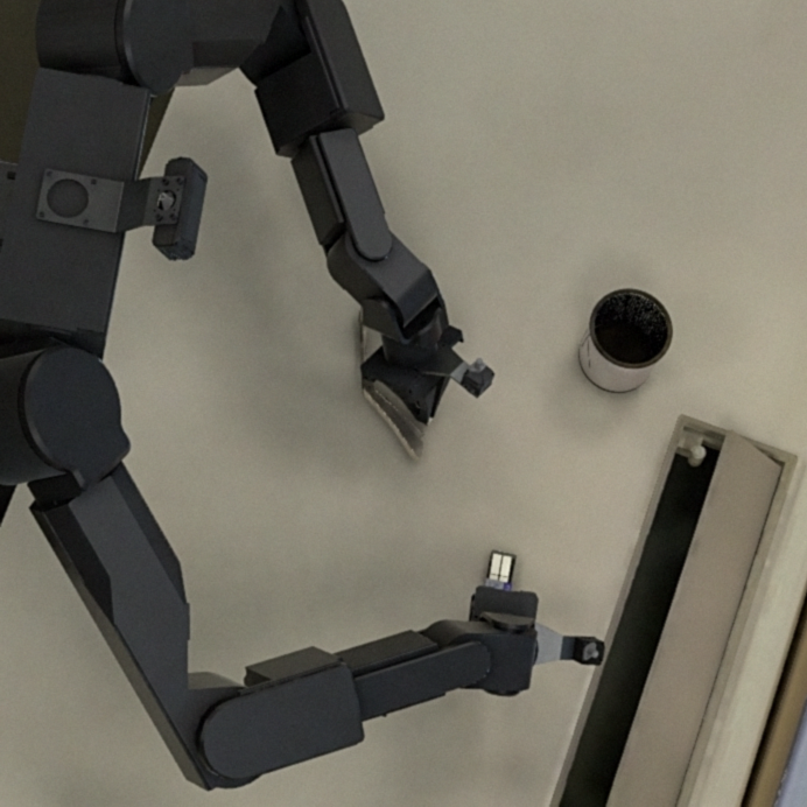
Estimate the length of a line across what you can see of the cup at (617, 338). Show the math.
Actual size ≈ 8.6 cm
Edges: (588, 327), (663, 355)
Size in the image = √((663 - 588)² + (355 - 327)²) = 80 px
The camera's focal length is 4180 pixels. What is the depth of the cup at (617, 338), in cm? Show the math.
Distance = focal length · actual size / size in the image = 4180 · 8.6 / 80 = 449.4 cm
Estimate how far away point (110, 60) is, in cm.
405.1
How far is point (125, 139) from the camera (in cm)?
401.5
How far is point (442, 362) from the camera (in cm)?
439.9
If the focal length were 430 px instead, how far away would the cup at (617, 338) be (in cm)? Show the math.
Distance = focal length · actual size / size in the image = 430 · 8.6 / 80 = 46.2 cm
